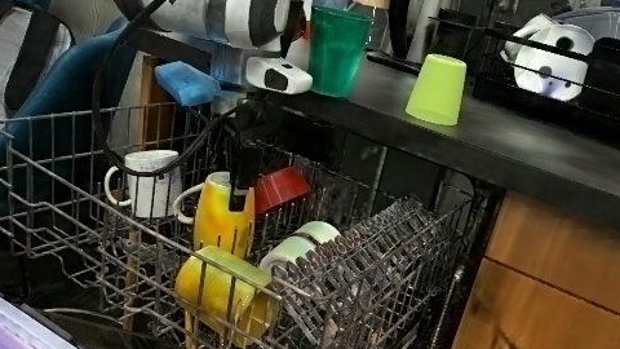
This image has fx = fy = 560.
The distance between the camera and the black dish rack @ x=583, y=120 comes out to 883 millimeters.
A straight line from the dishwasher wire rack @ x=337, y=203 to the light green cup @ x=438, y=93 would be 301 millimeters long.
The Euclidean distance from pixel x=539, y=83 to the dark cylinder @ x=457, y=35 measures 175 millimeters.
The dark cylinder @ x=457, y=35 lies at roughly 1035 millimeters from the camera.
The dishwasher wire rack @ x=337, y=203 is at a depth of 976 millimeters.
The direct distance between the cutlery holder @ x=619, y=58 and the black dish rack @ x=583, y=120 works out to 110 millimeters.
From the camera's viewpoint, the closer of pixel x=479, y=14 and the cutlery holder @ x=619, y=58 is the cutlery holder @ x=619, y=58.
